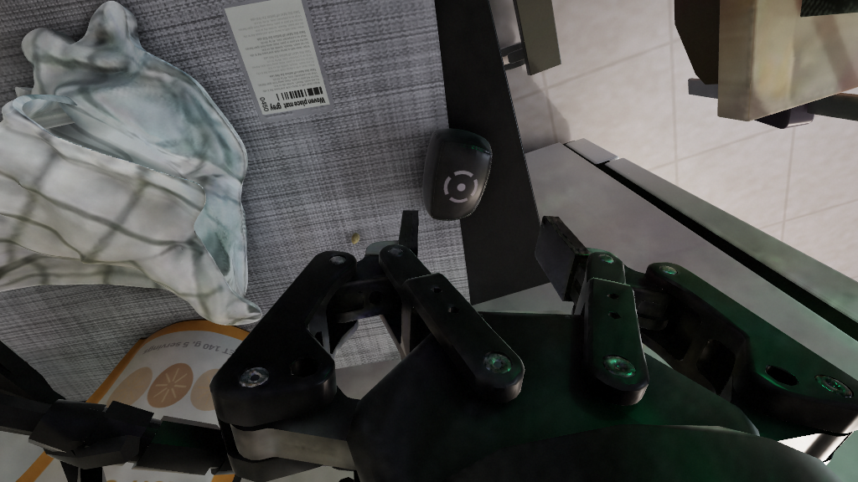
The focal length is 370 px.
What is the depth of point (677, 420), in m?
0.07
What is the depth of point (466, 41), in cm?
22.8
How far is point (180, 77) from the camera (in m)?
0.21
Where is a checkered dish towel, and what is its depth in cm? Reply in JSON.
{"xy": [81, 191], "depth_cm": 18.9}
